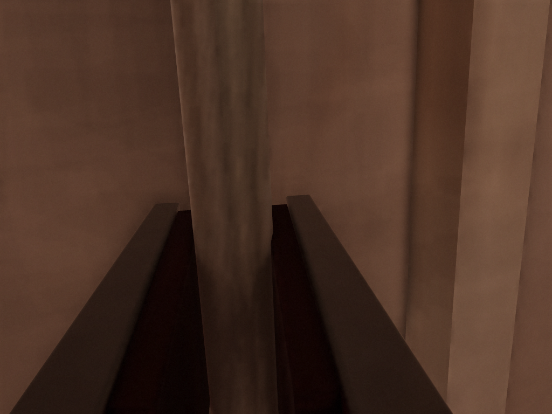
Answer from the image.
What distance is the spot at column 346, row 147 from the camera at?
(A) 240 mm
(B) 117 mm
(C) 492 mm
B
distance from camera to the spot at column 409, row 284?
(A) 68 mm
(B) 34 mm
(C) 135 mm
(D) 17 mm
C
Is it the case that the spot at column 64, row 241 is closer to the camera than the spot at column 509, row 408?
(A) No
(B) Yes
B
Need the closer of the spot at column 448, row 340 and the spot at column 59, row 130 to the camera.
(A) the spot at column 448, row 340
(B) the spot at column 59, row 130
B
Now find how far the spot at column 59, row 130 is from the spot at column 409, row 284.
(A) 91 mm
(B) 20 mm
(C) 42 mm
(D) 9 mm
A
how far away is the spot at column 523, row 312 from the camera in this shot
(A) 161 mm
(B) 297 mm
A
